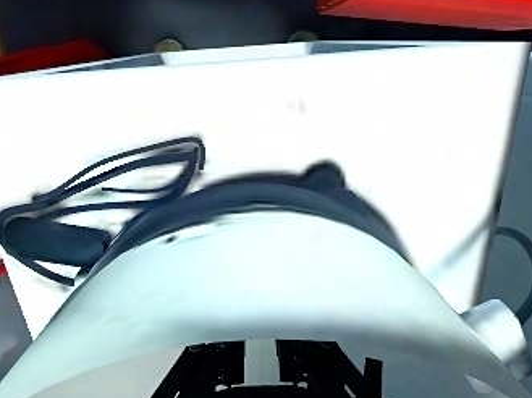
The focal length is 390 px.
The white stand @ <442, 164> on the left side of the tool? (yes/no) no
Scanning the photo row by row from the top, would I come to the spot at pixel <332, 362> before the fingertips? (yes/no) no
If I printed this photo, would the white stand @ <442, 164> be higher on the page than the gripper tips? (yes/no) yes
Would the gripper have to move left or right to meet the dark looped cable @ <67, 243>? left
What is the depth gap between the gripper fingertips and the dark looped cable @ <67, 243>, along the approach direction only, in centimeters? 8.0
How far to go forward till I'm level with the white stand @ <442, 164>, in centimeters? 10.4
